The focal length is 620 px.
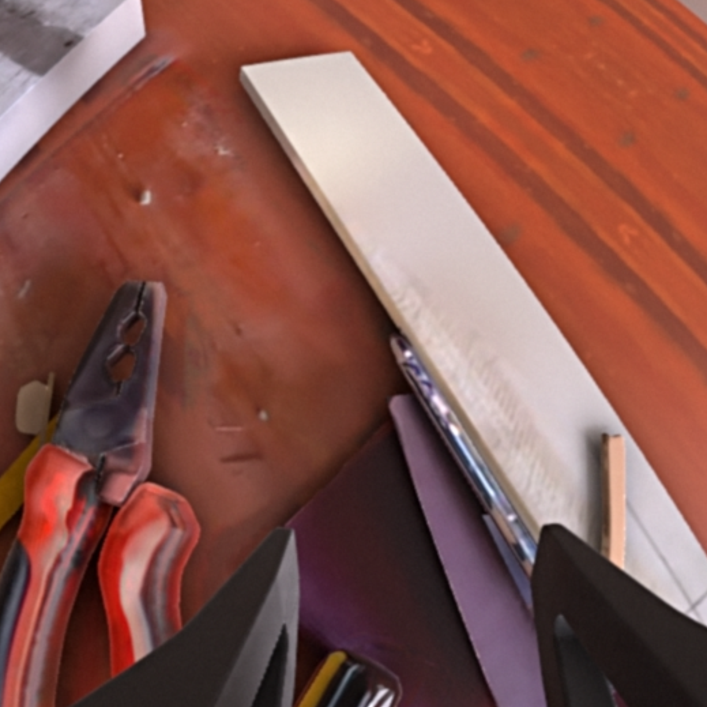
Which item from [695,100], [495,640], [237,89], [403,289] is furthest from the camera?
[695,100]

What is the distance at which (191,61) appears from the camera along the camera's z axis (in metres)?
0.279

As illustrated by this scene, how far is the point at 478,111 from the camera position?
0.291 meters

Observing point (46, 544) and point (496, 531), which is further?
point (496, 531)

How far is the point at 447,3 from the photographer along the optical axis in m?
0.321

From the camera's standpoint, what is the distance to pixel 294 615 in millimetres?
92

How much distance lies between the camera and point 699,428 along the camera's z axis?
0.798 ft

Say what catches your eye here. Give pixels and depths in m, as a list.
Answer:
- red black pliers [153,544]: 0.180 m

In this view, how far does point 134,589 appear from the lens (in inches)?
6.86

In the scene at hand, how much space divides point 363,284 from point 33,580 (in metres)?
0.164

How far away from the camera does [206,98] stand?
0.271 metres

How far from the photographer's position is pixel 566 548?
8.1cm

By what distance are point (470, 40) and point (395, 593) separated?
0.925 feet

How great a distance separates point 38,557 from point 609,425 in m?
0.206

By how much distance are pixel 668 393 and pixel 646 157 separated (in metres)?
0.134

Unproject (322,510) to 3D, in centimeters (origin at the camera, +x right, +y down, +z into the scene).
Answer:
(-1.1, 5.4, 21.0)

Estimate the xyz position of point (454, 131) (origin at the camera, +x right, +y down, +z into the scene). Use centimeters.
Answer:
(4.9, -10.6, 28.3)

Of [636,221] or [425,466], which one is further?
[636,221]
